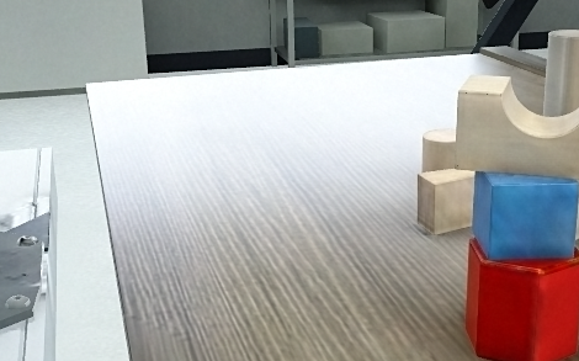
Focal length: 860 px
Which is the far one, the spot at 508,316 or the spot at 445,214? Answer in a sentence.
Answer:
The spot at 445,214 is deeper.
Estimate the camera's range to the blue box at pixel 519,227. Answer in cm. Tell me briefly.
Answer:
Somewhere near 29.9 centimeters.
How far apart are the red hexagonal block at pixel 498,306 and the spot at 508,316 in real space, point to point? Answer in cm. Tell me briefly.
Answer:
About 0.5 centimeters.
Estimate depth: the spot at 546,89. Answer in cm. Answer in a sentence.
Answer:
It's 48.0 centimeters away.
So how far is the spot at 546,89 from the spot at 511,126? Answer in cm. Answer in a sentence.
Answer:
It's about 19.6 centimeters.
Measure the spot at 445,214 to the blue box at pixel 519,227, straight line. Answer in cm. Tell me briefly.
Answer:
Estimated: 13.1 centimeters.
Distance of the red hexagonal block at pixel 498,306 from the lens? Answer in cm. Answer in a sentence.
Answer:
I'd say 30.6 centimeters.
